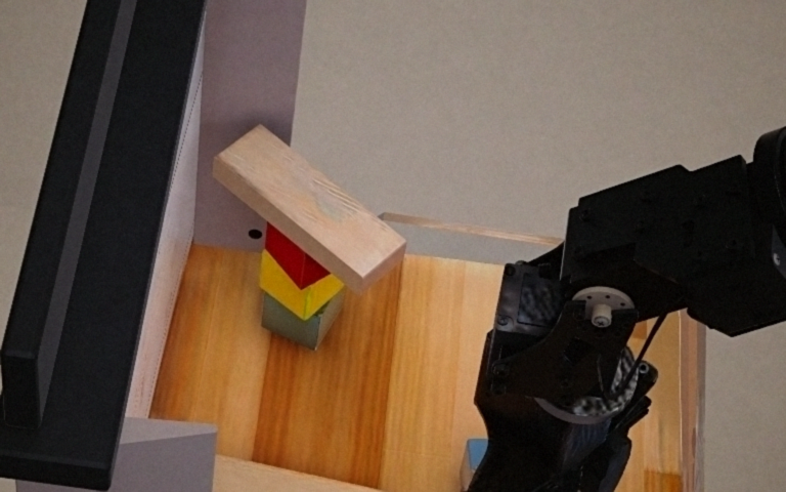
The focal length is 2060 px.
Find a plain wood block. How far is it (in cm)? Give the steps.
Location: (259, 165)
Edges: (231, 144), (387, 272)
Span in pixels = √((387 - 231)² + (272 - 144)²) = 202 px
Actual span ≈ 9.2 cm
Depth = focal length · actual span / span in pixels = 2060 · 9.2 / 202 = 93.8 cm
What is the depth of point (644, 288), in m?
0.681
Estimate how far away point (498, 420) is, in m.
0.787
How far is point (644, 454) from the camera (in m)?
0.962
